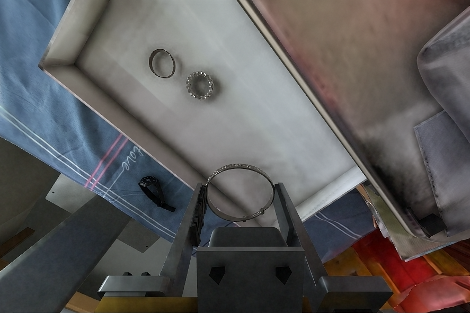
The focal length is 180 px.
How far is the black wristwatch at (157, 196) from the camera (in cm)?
42.5
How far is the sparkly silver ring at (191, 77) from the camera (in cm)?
14.7
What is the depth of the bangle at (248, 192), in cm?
15.7
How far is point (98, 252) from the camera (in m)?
0.526
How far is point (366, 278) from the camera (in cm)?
7.4
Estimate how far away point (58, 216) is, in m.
1.368
